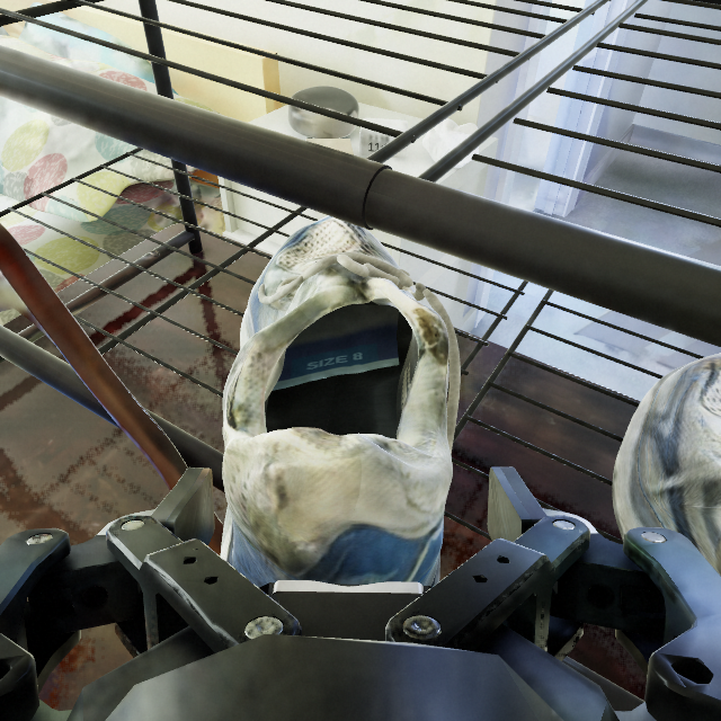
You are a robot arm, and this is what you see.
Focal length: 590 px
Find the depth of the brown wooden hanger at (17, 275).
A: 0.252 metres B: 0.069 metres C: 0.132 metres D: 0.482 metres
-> A
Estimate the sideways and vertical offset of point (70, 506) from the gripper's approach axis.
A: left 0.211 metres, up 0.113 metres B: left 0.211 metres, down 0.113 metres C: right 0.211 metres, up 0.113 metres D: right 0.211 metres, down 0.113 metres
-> B
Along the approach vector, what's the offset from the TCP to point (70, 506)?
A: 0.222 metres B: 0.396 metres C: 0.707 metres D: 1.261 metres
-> A
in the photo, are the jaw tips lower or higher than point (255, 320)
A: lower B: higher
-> A
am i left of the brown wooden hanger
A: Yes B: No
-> B
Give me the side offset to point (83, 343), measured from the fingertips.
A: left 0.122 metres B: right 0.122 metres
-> A
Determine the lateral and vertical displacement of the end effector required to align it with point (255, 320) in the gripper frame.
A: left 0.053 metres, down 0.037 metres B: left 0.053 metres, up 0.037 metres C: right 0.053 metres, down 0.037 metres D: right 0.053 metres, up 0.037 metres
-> B
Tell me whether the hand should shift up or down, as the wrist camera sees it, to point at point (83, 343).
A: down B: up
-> B
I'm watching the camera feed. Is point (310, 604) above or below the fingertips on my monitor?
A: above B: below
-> B
